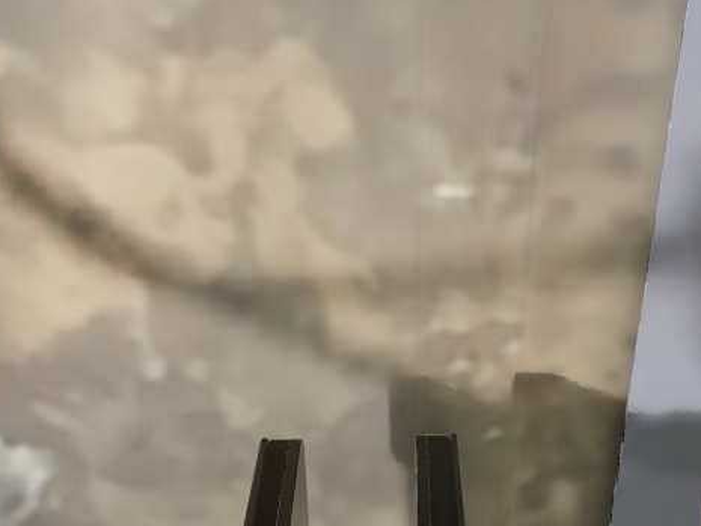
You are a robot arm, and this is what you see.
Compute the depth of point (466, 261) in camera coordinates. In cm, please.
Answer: About 16.6 centimetres from the camera.
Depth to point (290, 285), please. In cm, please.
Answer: Around 17.0 centimetres.
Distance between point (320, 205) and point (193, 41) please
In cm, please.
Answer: About 3.6 centimetres, straight-line.
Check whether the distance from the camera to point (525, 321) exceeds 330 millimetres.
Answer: no
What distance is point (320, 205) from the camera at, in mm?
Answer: About 162 millimetres.
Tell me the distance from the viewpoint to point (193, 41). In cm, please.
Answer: Looks like 15.0 centimetres.
